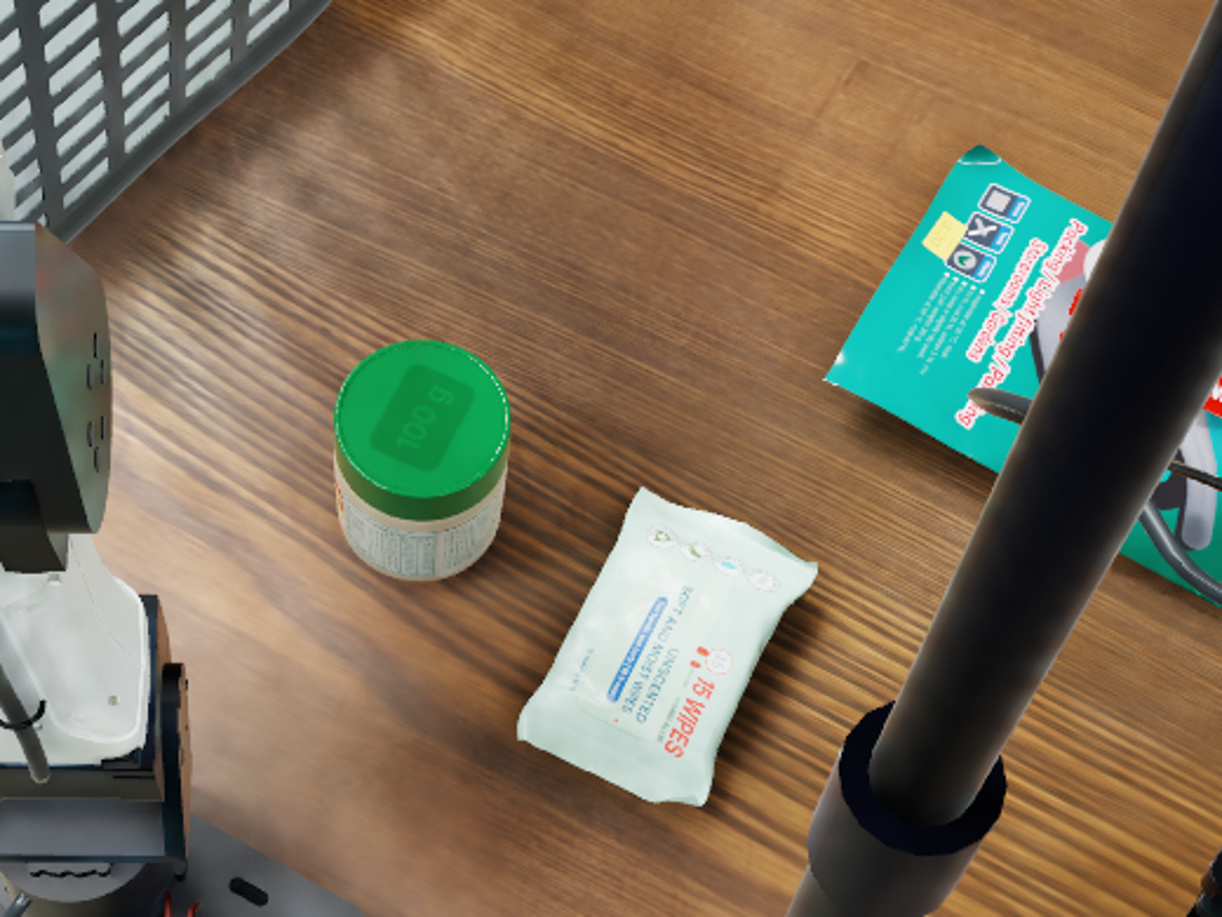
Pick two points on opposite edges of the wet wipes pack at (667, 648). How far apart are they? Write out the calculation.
Physical span ~ 7.0 cm
Opposite edges: (582, 607), (744, 686)
Span in pixels = sqrt((744 - 582)**2 + (686 - 607)**2) = 180 px
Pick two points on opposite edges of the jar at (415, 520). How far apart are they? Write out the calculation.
Physical span ~ 6.3 cm
Opposite edges: (338, 515), (497, 526)
Span in pixels = sqrt((497 - 338)**2 + (526 - 515)**2) = 159 px
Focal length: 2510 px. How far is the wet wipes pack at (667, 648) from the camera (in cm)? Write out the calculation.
Depth = focal length * physical span / span in pixels = 2510 * 7.0 / 180 = 97.6 cm
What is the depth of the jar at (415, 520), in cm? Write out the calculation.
Depth = focal length * physical span / span in pixels = 2510 * 6.3 / 159 = 99.5 cm
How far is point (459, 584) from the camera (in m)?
1.00
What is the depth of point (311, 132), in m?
1.09
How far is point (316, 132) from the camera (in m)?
1.09
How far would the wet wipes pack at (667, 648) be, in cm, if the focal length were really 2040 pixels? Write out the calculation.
Depth = focal length * physical span / span in pixels = 2040 * 7.0 / 180 = 79.3 cm
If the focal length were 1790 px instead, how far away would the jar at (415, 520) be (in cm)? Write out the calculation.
Depth = focal length * physical span / span in pixels = 1790 * 6.3 / 159 = 70.9 cm
